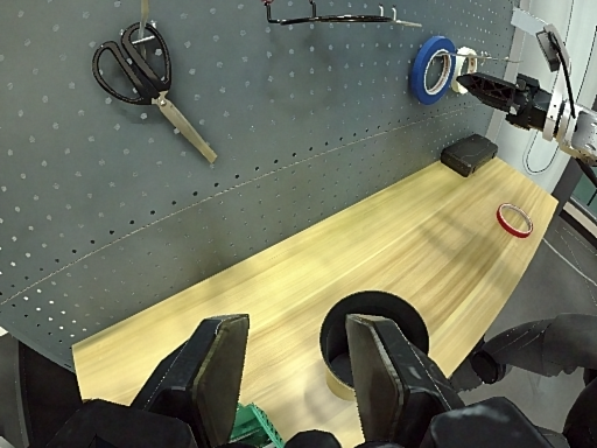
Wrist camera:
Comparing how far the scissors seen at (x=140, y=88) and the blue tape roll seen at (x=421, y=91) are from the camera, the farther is the blue tape roll.
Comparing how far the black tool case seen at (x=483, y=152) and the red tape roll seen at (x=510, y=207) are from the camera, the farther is the black tool case.
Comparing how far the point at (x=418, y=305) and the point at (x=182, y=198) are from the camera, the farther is the point at (x=418, y=305).
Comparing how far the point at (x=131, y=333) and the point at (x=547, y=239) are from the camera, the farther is the point at (x=547, y=239).
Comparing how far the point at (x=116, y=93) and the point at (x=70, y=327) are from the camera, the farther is the point at (x=70, y=327).
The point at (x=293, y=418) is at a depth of 24.0 centimetres.
